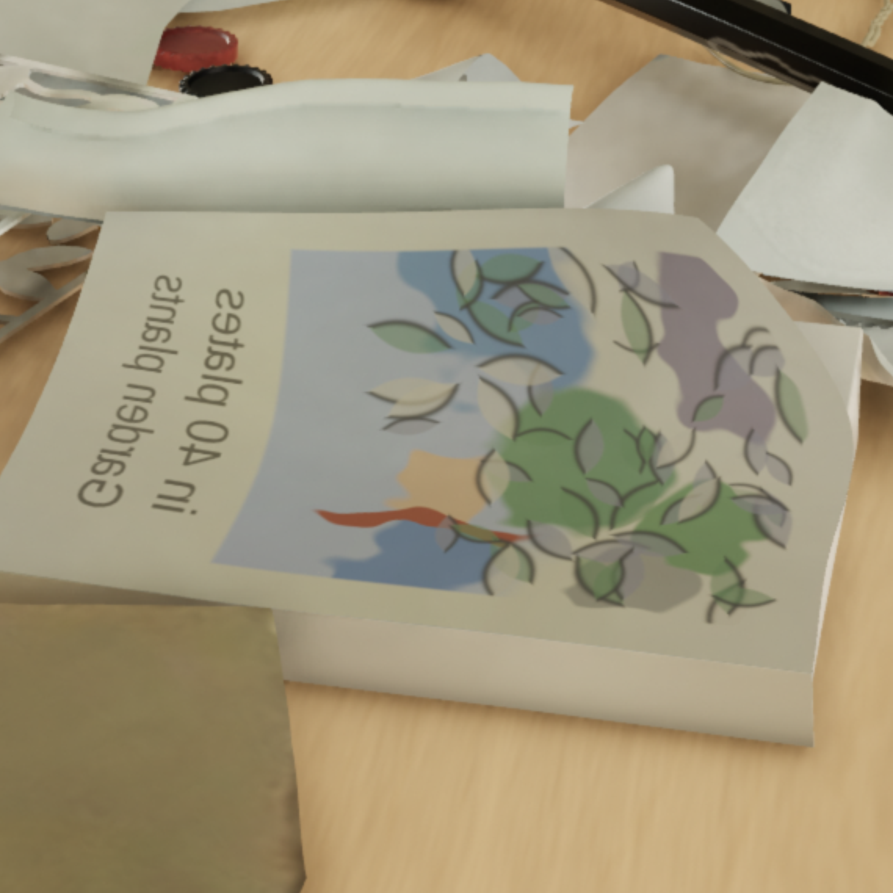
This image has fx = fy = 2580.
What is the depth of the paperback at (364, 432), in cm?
63.3
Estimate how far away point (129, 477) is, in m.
0.616
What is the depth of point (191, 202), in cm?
69.1
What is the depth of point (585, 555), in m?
0.583
